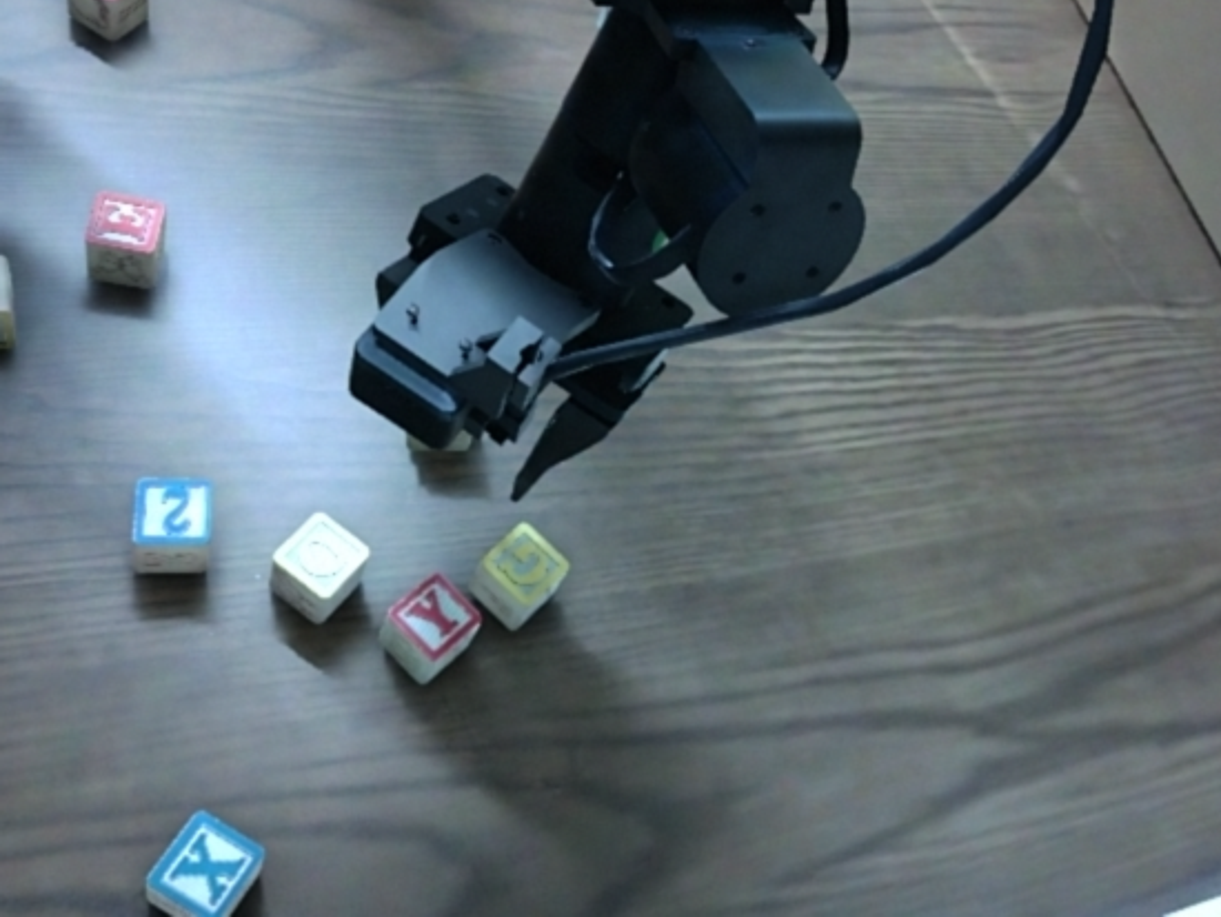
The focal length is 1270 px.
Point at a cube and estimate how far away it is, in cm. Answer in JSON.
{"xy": [169, 527], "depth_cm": 52.5}
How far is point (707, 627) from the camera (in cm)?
62.2
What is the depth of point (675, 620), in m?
0.618
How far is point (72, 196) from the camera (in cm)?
62.3
